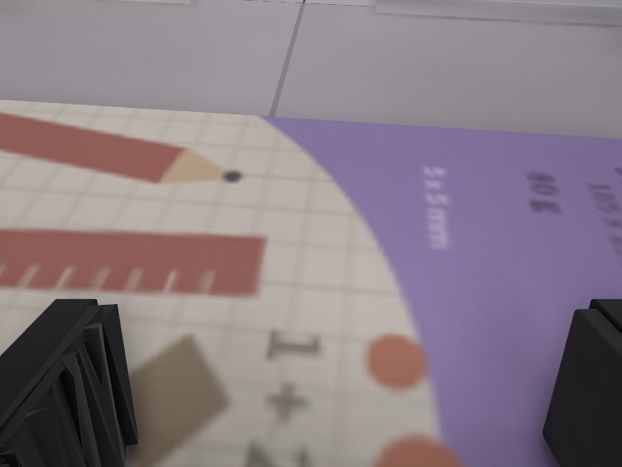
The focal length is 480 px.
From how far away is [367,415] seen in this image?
0.089m

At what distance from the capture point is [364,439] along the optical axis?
0.281ft

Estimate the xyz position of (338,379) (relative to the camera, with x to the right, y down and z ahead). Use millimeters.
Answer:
(5, 29, 94)

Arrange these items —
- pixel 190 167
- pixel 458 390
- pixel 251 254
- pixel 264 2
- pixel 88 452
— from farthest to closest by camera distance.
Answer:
1. pixel 264 2
2. pixel 190 167
3. pixel 251 254
4. pixel 458 390
5. pixel 88 452

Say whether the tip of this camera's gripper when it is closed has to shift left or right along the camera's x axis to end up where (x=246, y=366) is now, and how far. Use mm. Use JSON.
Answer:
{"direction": "left", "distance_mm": 18}

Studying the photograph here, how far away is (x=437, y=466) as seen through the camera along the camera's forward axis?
83mm

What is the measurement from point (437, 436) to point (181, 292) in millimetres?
61

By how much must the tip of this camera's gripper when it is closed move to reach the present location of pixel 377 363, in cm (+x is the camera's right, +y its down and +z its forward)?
(0.8, 0.3, 1.6)

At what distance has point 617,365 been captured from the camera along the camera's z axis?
6.4cm

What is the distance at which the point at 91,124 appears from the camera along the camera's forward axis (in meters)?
0.153

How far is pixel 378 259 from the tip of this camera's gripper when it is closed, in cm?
4.0

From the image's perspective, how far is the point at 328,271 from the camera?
0.368 feet

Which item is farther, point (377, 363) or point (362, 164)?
point (362, 164)

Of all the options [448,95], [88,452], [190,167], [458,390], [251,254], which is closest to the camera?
[88,452]

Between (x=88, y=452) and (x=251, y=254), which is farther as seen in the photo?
(x=251, y=254)

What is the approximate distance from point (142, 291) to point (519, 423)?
82mm

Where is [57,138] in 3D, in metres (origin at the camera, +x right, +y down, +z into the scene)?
(-0.079, -0.030, 0.148)

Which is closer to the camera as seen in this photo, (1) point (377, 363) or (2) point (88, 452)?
(2) point (88, 452)

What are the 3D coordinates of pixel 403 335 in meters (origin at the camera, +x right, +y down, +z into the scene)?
(0.020, 0.021, 0.100)

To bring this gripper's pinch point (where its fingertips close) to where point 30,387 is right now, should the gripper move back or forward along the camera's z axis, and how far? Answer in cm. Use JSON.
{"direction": "back", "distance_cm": 2.4}

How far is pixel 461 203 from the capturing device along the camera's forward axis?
12.8 cm

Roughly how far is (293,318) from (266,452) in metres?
0.028

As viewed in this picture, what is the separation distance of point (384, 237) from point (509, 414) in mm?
48

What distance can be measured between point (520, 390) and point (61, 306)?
83 millimetres

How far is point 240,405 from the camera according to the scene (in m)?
0.090

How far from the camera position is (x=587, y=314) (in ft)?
0.238

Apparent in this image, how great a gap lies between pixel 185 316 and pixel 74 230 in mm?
42
